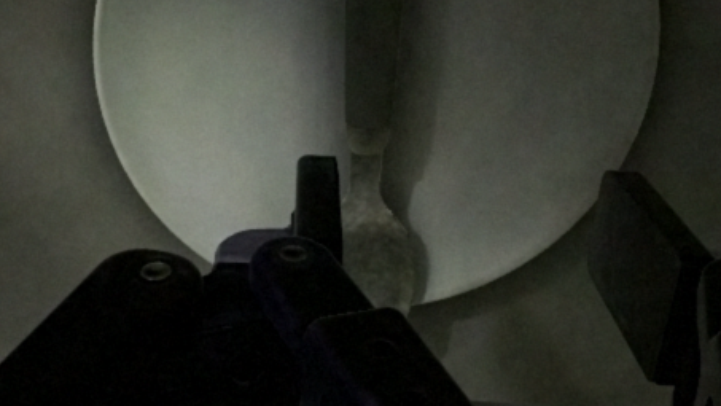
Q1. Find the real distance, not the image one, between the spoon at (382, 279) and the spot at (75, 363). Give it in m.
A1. approximately 0.155 m

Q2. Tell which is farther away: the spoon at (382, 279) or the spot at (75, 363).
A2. the spoon at (382, 279)

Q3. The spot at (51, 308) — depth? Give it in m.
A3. approximately 0.263 m

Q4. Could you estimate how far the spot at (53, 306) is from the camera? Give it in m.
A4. approximately 0.263 m

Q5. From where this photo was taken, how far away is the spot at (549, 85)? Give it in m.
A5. approximately 0.234 m

